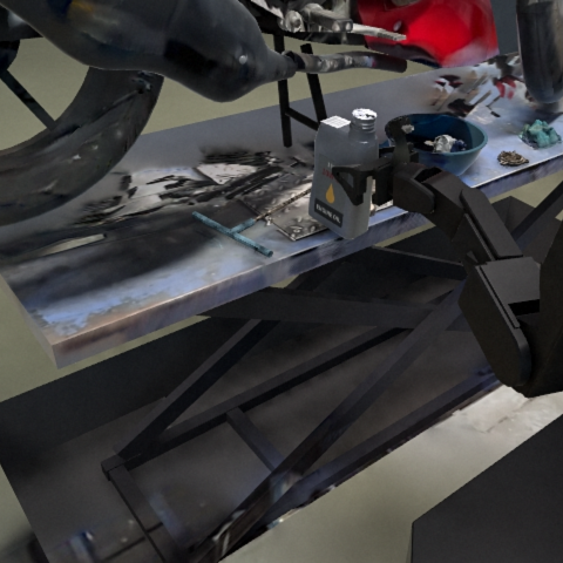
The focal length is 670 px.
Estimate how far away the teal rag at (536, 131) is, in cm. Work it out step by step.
Physical span ~ 8.9 cm
Opposite edges: (524, 125), (557, 141)
Apparent span = sqrt((557 - 524)**2 + (141 - 125)**2) = 37 px
Depth = focal length * physical span / apparent span = 670 * 8.9 / 37 = 161.2 cm
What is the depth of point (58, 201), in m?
1.091
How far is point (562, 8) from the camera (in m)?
1.506
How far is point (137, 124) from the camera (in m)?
1.117
